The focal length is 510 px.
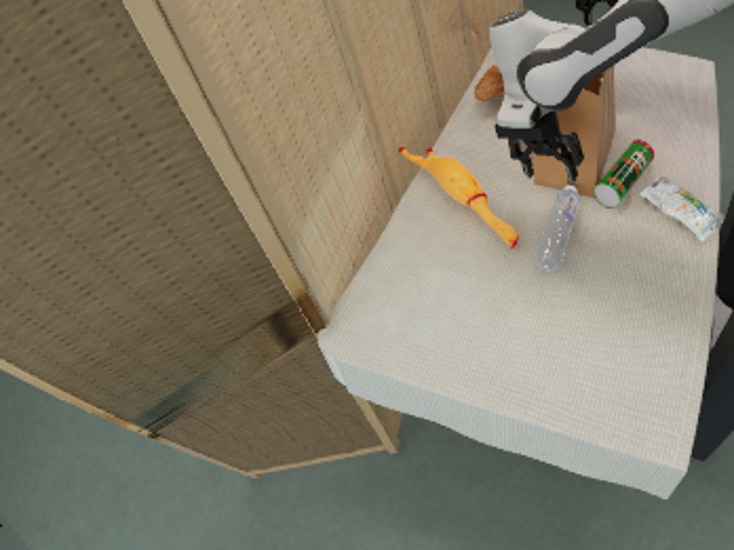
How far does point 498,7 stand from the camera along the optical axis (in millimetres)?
1947

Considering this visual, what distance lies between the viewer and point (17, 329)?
2.534ft

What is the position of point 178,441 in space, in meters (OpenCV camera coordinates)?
(-0.512, 0.441, 1.268)

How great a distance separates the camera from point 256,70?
75.6cm

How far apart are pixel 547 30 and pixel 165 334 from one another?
33.71 inches

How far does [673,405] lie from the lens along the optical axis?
75.9 centimetres

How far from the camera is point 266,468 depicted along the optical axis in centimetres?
157.3

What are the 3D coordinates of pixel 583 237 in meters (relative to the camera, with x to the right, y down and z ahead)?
(0.466, -0.089, 1.043)

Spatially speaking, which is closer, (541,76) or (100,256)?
(541,76)

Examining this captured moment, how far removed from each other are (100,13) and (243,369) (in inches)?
30.59

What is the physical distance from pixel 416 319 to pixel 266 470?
906mm

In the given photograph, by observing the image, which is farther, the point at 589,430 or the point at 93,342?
the point at 93,342

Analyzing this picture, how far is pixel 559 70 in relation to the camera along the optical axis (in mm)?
652

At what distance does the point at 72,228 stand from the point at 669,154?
132.3 cm

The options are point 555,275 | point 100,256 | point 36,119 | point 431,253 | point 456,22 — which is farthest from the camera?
point 456,22

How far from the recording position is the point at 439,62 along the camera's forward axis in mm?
1624

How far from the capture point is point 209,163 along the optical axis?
714mm
